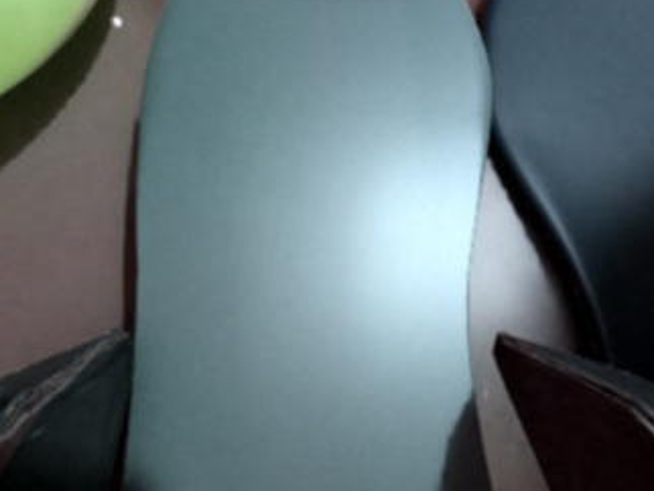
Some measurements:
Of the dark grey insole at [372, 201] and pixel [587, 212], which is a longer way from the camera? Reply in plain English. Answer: The farther one is pixel [587, 212].
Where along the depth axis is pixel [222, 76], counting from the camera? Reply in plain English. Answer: That's 9.1 cm.
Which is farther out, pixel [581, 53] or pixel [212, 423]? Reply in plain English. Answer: Farther: pixel [581, 53]
